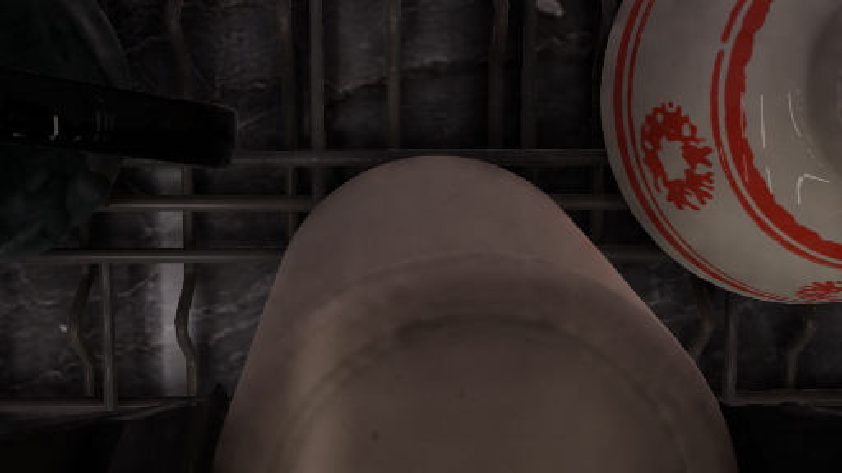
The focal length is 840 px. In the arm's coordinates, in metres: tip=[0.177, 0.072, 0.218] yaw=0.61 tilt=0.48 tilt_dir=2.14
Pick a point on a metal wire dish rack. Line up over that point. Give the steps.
Metal wire dish rack: at (532, 156)
Where the gripper would land: (432, 258)
Gap right in the picture ≈ 0.027 m
Gap up in the picture ≈ 0.030 m
Picture right, in the arm's axes = (cos(yaw), sin(yaw)) = (cos(0.61), sin(0.61)) = (0.820, 0.573)
Picture up, in the arm's axes = (-sin(yaw), cos(yaw)) = (-0.573, 0.820)
Move = gap right × picture right + gap up × picture up = 0.027 × (0.820, 0.573) + 0.030 × (-0.573, 0.820) = (0.005, 0.040) m
Goal = tip + move = (0.177, 0.072) + (0.005, 0.040) = (0.182, 0.112) m
Distance to move = √(0.005² + 0.040²) = 0.040 m
Lined up to begin with (within 0.02 m)? 0.040 ≥ 0.02, so no
